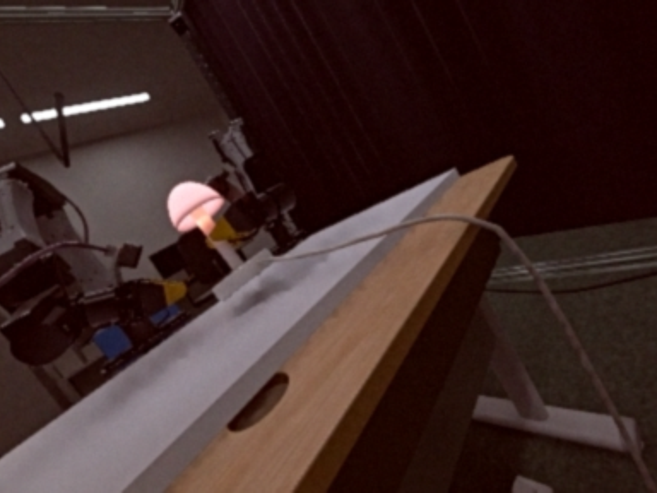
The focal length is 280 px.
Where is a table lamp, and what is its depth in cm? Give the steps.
Location: (199, 199)
Endpoints: (171, 192), (249, 280)
Span in pixels = √((249 − 171)² + (280 − 192)²) = 118 px
Real span ≈ 19.0 cm
Distance = focal length × real span ÷ span in pixels = 280 × 19.0 ÷ 118 = 45.1 cm
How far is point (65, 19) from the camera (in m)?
1.435
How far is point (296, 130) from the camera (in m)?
2.259
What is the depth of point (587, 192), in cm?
117.9
